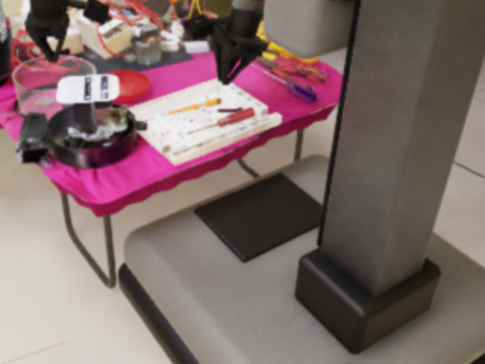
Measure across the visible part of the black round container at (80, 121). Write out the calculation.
True span ≈ 20.3 cm
Opposite edges: (23, 121), (136, 121)
Apparent span = 136 - 23 = 113 px
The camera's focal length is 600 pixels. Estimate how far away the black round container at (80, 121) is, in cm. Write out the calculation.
Depth = focal length · true span / apparent span = 600 · 20.3 / 113 = 107.8 cm
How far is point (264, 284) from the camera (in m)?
0.928
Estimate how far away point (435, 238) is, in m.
1.003
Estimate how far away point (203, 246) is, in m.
0.999
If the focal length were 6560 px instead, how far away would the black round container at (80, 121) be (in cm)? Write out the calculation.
Depth = focal length · true span / apparent span = 6560 · 20.3 / 113 = 1178.5 cm
